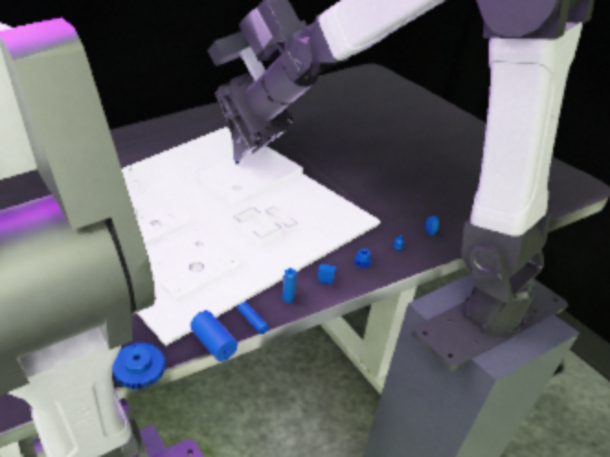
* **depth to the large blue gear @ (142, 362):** 587mm.
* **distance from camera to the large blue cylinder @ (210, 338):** 615mm.
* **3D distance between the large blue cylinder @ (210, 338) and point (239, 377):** 961mm.
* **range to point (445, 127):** 1108mm.
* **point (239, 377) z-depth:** 1524mm.
